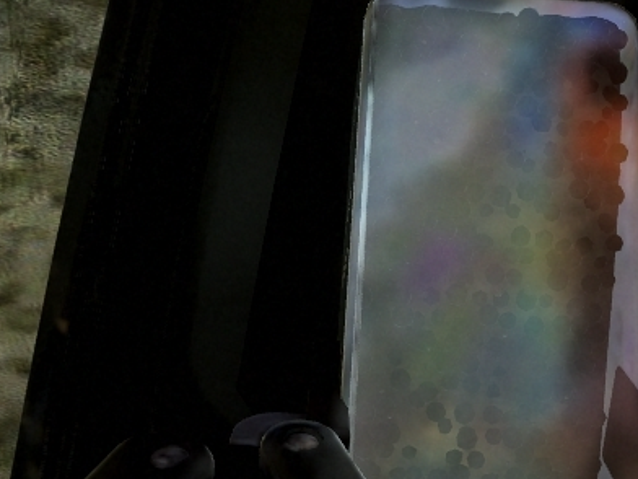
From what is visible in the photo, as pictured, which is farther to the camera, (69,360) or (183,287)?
(183,287)

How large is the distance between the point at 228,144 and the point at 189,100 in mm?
16

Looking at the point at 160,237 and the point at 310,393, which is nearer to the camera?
the point at 310,393

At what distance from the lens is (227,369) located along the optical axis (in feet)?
0.728

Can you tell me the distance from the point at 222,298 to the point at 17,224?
0.058m

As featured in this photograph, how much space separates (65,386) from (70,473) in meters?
0.020

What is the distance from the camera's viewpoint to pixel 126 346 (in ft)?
0.672

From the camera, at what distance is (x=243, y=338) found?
0.222 metres

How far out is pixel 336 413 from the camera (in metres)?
0.137

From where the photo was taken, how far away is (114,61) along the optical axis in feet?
0.603

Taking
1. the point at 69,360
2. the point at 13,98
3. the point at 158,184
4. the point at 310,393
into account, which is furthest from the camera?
the point at 13,98

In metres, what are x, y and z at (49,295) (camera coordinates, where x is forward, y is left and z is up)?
(0.181, 0.057, -0.012)

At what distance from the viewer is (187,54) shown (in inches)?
8.27

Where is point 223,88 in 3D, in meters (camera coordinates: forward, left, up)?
(0.226, 0.026, 0.040)

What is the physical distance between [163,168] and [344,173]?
47mm

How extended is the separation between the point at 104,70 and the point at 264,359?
83 mm

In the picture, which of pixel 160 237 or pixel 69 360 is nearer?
pixel 69 360

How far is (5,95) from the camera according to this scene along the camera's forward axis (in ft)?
0.749

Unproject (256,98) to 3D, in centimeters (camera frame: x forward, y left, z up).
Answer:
(22.6, 1.7, 3.8)

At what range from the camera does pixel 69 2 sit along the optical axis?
230mm

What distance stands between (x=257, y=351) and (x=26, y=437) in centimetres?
6.2

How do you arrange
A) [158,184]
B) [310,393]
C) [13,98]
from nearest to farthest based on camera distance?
[310,393]
[158,184]
[13,98]

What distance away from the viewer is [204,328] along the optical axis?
8.76 inches
